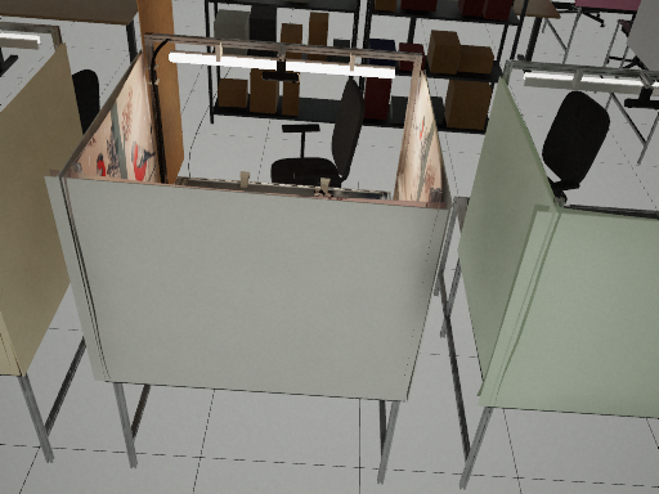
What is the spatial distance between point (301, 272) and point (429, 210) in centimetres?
51.4

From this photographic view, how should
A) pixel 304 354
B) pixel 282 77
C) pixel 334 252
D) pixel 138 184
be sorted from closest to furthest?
pixel 138 184, pixel 334 252, pixel 304 354, pixel 282 77

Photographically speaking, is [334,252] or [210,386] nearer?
[334,252]

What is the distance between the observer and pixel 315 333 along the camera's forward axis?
102.98 inches

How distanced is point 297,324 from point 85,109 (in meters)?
2.549

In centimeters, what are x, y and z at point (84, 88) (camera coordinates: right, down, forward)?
(-153.3, -99.4, 421.6)

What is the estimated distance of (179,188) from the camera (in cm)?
220.9

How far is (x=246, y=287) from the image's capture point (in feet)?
8.119

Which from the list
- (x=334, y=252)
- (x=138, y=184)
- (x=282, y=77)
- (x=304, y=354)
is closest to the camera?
(x=138, y=184)

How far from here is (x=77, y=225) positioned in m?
2.318

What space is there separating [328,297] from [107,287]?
820mm

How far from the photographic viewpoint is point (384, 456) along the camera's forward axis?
3.171 m

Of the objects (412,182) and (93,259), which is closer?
(93,259)

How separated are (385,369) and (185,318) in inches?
32.39

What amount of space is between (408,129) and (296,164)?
61.44 inches

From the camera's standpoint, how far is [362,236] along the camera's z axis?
2309mm

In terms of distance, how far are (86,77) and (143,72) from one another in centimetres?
134.5

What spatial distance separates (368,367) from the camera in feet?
8.949

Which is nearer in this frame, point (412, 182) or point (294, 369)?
point (294, 369)

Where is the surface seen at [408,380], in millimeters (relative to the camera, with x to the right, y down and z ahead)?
(325, 547, 2770)

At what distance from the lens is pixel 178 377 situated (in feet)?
9.196

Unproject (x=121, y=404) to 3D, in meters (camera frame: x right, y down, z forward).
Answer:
(-0.921, 0.699, 2.988)

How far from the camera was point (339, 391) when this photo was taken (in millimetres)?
2829
